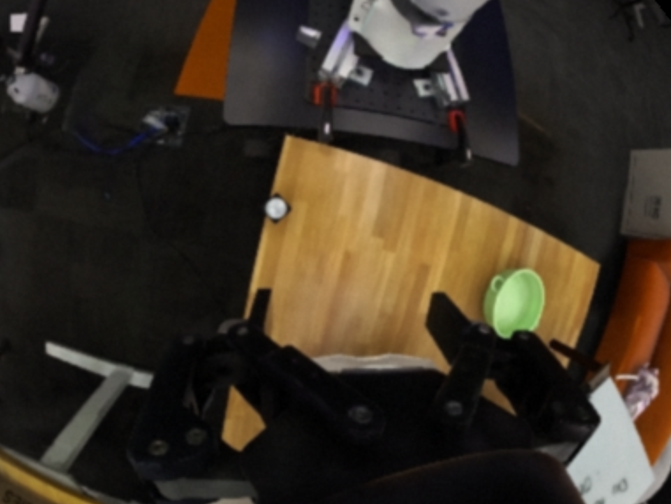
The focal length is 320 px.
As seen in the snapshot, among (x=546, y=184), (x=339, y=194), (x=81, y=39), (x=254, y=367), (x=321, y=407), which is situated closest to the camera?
(x=321, y=407)

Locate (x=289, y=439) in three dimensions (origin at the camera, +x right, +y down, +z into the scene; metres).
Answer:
(-0.010, 0.046, 0.068)

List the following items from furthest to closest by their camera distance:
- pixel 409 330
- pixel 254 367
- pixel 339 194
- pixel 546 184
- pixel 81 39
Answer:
pixel 546 184 > pixel 81 39 > pixel 409 330 > pixel 339 194 > pixel 254 367

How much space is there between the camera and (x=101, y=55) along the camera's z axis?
37.57 inches

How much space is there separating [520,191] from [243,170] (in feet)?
4.384

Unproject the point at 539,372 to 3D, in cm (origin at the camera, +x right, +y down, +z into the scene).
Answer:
(7.9, 4.2, 9.7)

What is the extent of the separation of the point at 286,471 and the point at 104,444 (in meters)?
1.914

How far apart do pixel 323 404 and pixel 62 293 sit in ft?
5.148

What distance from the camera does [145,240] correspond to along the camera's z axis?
1.113 metres

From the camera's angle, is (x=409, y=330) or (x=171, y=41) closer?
(x=409, y=330)

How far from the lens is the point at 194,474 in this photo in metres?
0.058

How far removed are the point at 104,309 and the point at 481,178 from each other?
1819 millimetres

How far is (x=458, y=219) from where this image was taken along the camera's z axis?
584mm

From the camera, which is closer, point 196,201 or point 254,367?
point 254,367

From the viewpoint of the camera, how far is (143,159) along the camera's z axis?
1073 millimetres

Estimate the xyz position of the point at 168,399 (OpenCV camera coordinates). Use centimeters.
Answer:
(-4.5, 4.0, 7.1)

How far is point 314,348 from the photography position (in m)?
0.557

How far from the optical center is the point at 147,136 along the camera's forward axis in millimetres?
1057

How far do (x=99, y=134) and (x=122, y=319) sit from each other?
0.820 m

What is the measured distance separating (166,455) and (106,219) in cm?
136.8

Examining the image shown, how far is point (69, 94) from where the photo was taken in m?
0.943

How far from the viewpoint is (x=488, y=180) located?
4.561ft
